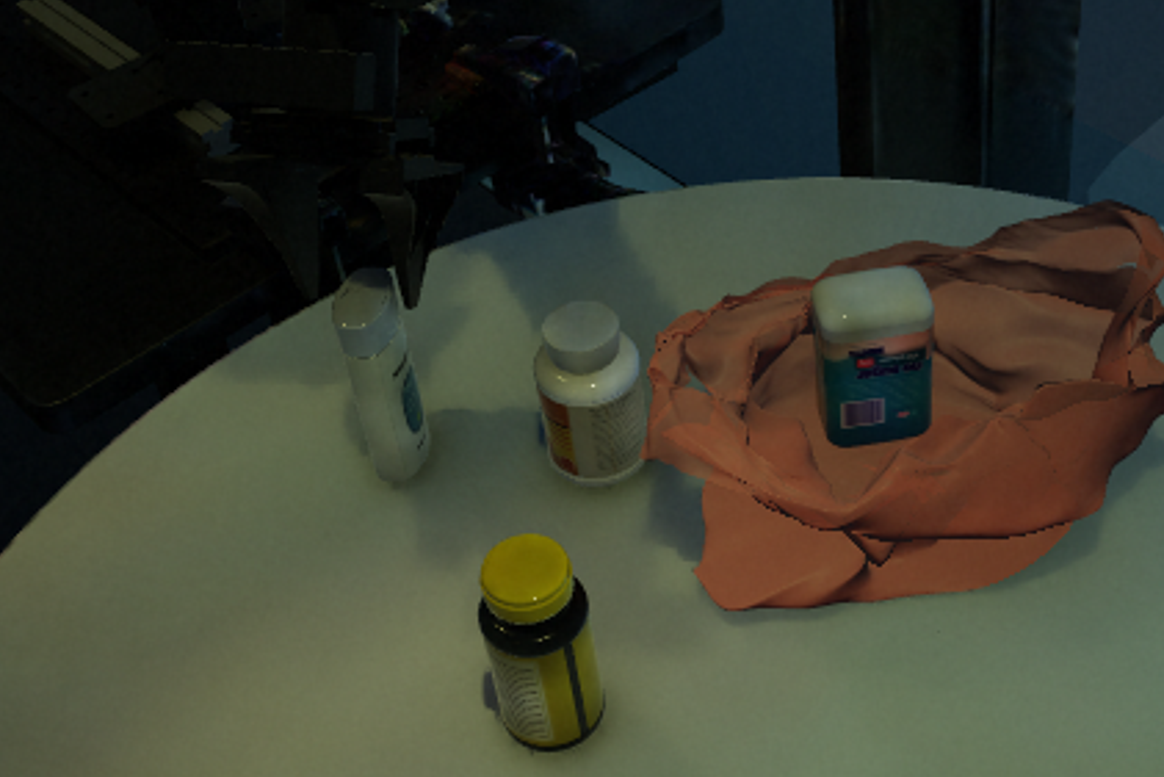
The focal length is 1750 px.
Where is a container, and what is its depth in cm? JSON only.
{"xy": [894, 305], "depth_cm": 88.9}
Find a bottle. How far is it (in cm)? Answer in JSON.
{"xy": [609, 399], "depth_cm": 90.4}
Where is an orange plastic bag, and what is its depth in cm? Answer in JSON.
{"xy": [836, 526], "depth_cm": 80.6}
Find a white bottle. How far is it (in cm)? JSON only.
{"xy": [374, 391], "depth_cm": 91.4}
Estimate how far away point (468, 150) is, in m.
1.24
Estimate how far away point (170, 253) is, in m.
1.19
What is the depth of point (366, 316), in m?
0.89
